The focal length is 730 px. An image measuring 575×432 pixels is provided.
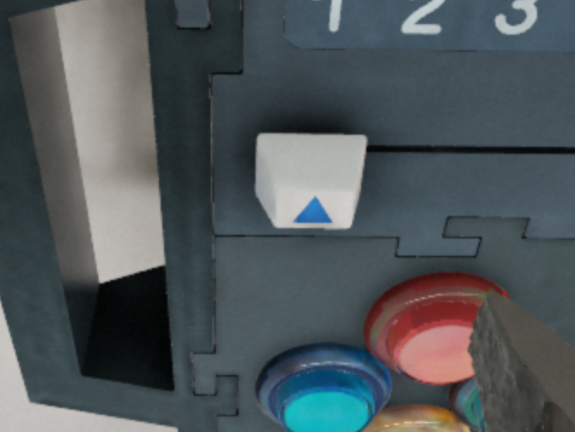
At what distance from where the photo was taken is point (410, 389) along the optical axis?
18.4 centimetres

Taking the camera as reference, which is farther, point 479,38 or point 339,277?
point 339,277

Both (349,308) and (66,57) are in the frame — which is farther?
(66,57)

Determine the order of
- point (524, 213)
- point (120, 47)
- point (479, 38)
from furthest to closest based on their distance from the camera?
point (120, 47) > point (524, 213) > point (479, 38)

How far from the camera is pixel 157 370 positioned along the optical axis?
18.4 centimetres

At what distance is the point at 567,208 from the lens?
0.146 metres

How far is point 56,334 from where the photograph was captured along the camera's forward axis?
0.544ft

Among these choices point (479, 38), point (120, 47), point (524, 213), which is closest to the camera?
point (479, 38)

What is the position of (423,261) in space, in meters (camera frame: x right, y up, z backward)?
(0.028, -0.009, -0.154)

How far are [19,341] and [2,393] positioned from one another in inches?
6.87

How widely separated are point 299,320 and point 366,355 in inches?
0.75

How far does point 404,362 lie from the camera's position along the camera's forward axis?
0.529 feet

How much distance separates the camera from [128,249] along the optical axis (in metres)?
0.266

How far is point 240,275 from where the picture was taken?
155mm

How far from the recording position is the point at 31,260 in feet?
0.491

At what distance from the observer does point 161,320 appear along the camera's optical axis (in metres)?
0.196

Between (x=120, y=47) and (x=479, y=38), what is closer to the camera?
(x=479, y=38)

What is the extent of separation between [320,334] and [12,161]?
0.078 metres

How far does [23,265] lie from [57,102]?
0.035m

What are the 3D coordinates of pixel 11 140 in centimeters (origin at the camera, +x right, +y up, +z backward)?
(-5.0, 1.4, -13.0)

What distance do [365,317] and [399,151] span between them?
4.5 centimetres

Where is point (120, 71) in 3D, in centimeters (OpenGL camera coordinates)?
(-5.1, 4.4, -21.7)

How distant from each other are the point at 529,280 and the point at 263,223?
0.059 metres
